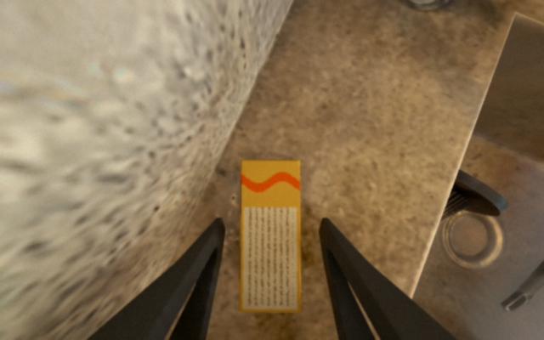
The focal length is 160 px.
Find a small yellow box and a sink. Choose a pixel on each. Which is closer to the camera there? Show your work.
Small yellow box: pixel (264, 253), depth ≈ 8.3 cm
Sink: pixel (510, 125), depth ≈ 22.6 cm
Depths: 8.3 < 22.6
Closer to the camera: small yellow box
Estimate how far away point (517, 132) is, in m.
0.23
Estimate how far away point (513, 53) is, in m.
0.16
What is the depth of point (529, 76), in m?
0.17
